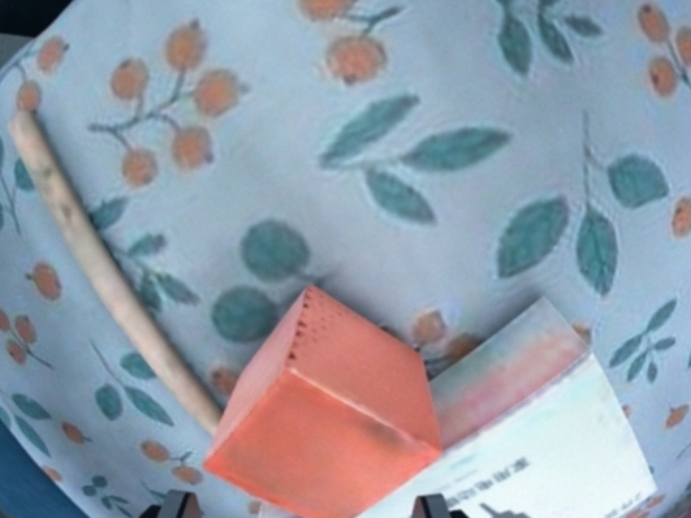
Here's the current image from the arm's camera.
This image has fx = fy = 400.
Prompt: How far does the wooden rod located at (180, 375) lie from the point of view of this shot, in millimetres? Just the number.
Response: 190

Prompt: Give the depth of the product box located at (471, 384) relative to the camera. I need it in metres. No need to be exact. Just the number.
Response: 0.17

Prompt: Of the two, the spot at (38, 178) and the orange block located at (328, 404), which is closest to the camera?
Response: orange block located at (328, 404)

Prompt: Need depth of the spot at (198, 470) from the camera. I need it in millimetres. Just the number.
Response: 235

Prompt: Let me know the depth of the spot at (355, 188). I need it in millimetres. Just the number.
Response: 167

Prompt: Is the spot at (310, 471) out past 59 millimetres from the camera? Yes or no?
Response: yes

